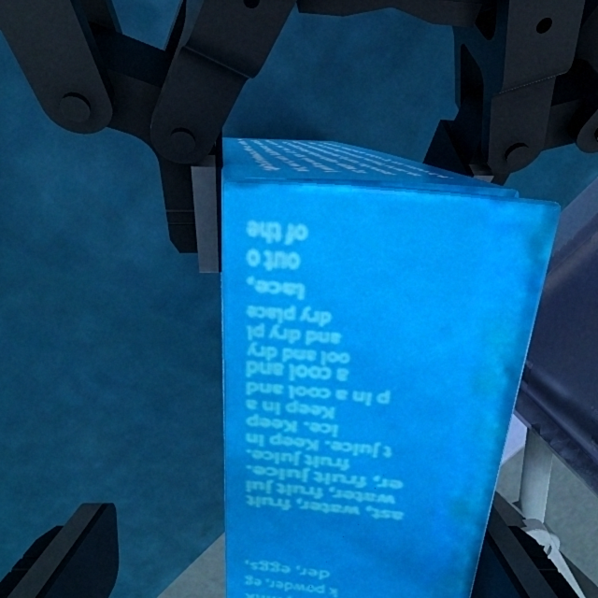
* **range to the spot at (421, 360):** 8.7cm
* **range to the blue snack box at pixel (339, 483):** 9.8cm
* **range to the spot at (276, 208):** 7.9cm
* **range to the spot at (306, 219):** 8.0cm
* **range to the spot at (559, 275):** 45.6cm
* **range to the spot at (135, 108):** 9.2cm
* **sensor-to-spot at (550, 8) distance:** 7.6cm
